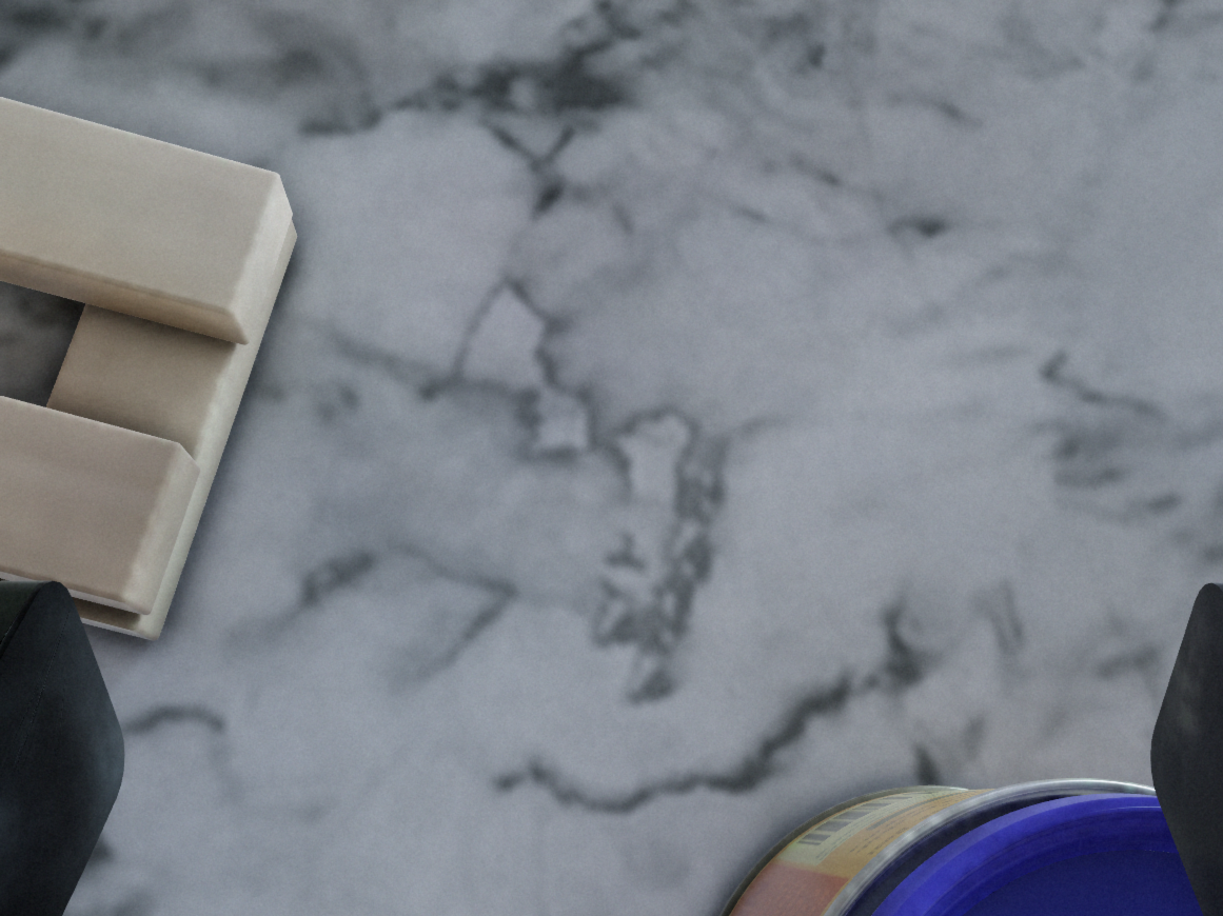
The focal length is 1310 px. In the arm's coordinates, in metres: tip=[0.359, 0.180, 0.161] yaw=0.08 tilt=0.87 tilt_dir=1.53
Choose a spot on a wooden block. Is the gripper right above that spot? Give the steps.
Wooden block: at (60, 175)
Where the gripper would land: (566, 680)
Gap right in the picture ≈ -0.080 m
Gap up in the picture ≈ 0.074 m
Picture right, in the arm's axes = (cos(yaw), sin(yaw)) = (cos(0.08), sin(0.08)) = (0.997, 0.080)
Picture up, in the arm's axes = (-sin(yaw), cos(yaw)) = (-0.080, 0.997)
Move = gap right * picture right + gap up * picture up = -0.080 * (0.997, 0.080) + 0.074 * (-0.080, 0.997) = (-0.086, 0.067) m
Goal = tip + move = (0.359, 0.180) + (-0.086, 0.067) = (0.273, 0.247) m
Distance to move = sqrt((-0.086)^2 + 0.067^2) = 0.109 m
Lined up (within 0.02 m)? 0.109 >= 0.02, so no
